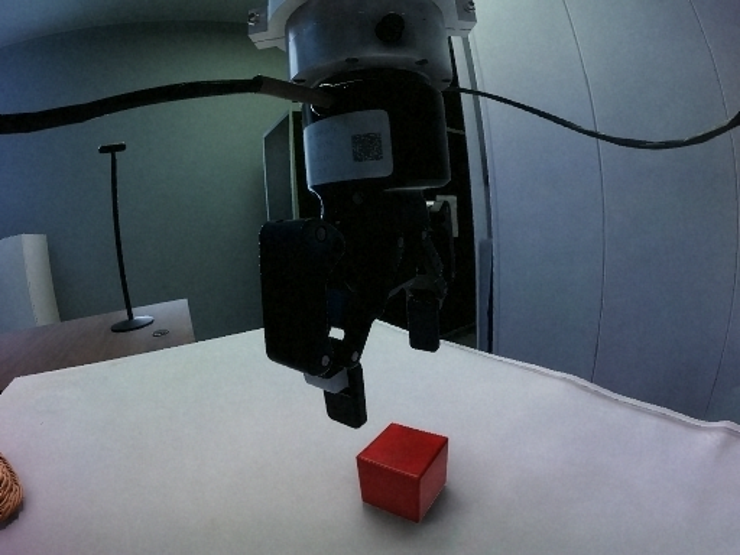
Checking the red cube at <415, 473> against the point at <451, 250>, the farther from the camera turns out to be the point at <451, 250>.
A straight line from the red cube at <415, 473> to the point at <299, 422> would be 18.4 centimeters long.
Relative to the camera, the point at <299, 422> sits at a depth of 32.8 centimeters.
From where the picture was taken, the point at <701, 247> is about 50.8 centimeters away.
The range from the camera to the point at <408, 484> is 18.1 centimeters.
